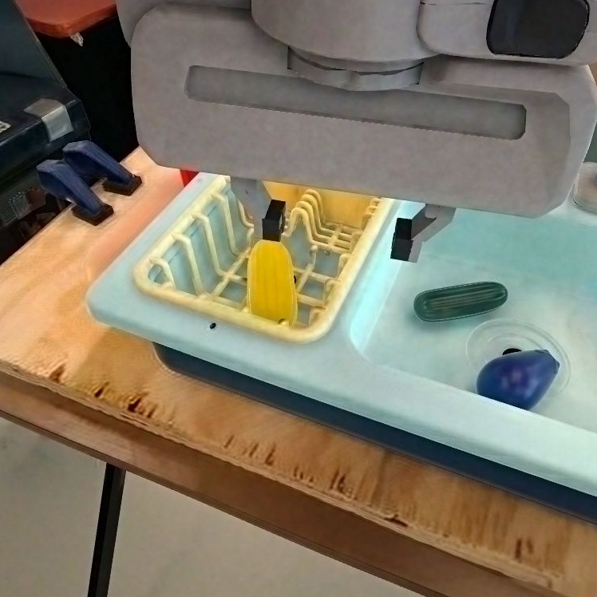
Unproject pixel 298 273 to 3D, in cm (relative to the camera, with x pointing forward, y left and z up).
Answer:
(39.6, 0.0, 1.9)

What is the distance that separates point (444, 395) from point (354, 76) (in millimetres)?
160

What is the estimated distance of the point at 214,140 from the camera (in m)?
0.243

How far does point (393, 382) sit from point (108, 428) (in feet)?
0.686

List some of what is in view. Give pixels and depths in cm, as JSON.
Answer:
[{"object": "yellow dish rack", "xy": [351, 211], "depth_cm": 40.5}, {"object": "dark green cucumber", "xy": [425, 306], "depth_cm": 36.1}, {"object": "blue clamp", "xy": [61, 176], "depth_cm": 48.5}]

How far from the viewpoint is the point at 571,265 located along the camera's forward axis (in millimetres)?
380

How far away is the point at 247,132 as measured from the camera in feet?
0.778

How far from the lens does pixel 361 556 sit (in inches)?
12.09

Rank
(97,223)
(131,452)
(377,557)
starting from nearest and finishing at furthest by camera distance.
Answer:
(377,557), (131,452), (97,223)

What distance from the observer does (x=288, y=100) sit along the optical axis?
0.225m

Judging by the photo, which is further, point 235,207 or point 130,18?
point 235,207

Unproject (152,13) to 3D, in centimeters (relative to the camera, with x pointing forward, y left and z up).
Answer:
(21.0, 5.8, 11.4)

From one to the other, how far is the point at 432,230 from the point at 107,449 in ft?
0.841

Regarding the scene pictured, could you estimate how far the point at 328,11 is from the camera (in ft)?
0.560

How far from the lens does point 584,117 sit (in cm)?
19.9

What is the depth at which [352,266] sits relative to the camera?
324 millimetres

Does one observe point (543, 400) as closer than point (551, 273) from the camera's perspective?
Yes

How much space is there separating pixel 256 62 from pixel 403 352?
0.217 m
